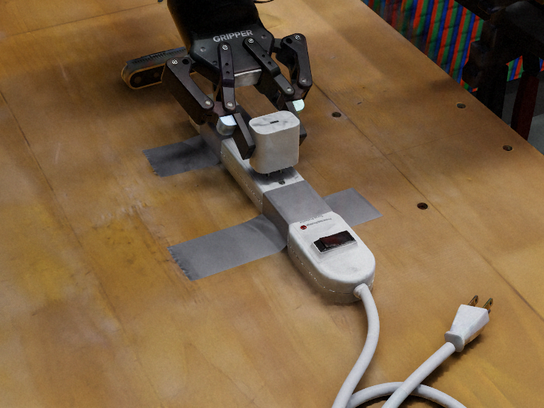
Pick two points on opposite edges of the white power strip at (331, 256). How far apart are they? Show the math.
Physical size ~ 5.5 cm
Edges: (306, 278), (357, 235)
Apparent size = sqrt((357 - 306)**2 + (278 - 235)**2) = 67 px
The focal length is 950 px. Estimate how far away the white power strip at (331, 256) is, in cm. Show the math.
Distance from the camera = focal length * physical size / apparent size = 950 * 5.5 / 67 = 78.0 cm
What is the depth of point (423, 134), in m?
0.946
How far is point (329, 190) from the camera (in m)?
0.874
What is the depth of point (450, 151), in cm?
92.5
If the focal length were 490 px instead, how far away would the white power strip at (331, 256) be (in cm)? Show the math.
Distance from the camera = focal length * physical size / apparent size = 490 * 5.5 / 67 = 40.2 cm
